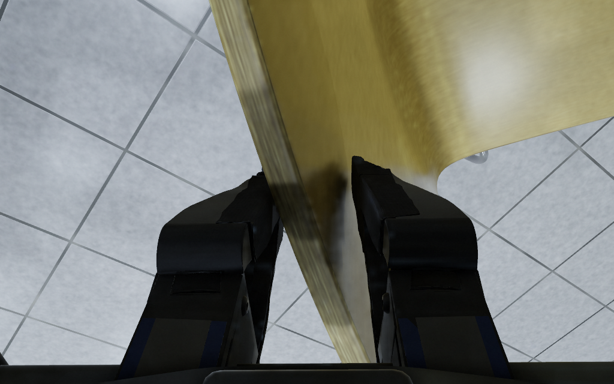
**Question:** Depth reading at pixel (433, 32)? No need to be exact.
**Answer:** 50 centimeters

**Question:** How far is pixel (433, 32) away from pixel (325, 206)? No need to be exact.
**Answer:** 43 centimeters

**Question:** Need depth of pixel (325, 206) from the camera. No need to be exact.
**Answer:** 14 centimeters

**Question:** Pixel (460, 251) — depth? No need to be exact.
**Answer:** 9 centimeters

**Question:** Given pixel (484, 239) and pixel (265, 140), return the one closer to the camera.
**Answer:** pixel (265, 140)

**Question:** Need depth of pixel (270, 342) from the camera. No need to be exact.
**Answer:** 141 centimeters

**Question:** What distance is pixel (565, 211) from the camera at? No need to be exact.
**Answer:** 125 centimeters

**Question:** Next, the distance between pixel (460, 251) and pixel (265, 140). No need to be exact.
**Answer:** 5 centimeters

